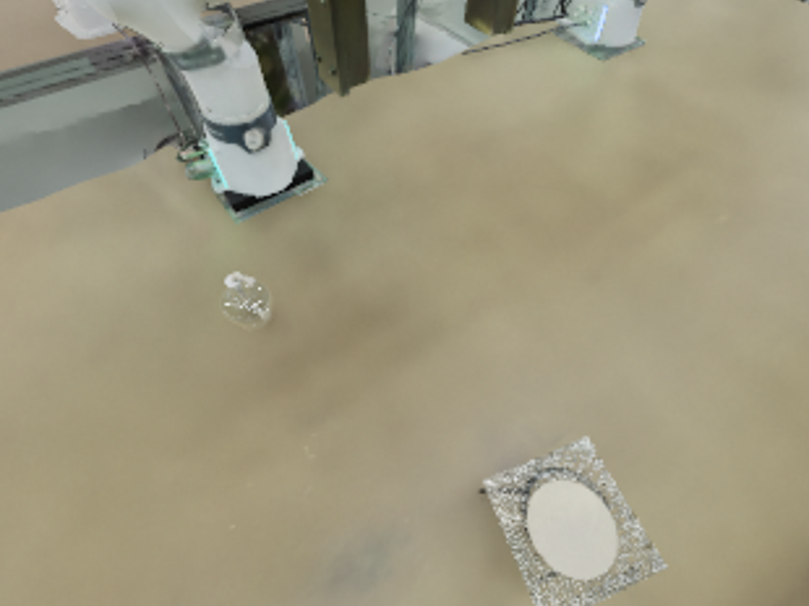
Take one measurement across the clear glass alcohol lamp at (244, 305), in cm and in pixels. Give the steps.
Physical size ≈ 7.4 cm
Edges: (219, 305), (270, 305)
Size in pixels = 270 - 219 = 51 px
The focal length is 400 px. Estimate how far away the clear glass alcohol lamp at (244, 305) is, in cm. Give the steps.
Distance = focal length · physical size / size in pixels = 400 · 7.4 / 51 = 58.0 cm
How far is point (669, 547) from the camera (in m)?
0.48
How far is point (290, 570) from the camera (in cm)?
46.7
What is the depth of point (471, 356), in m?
0.61
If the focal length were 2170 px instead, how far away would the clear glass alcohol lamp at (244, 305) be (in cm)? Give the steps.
Distance = focal length · physical size / size in pixels = 2170 · 7.4 / 51 = 314.9 cm
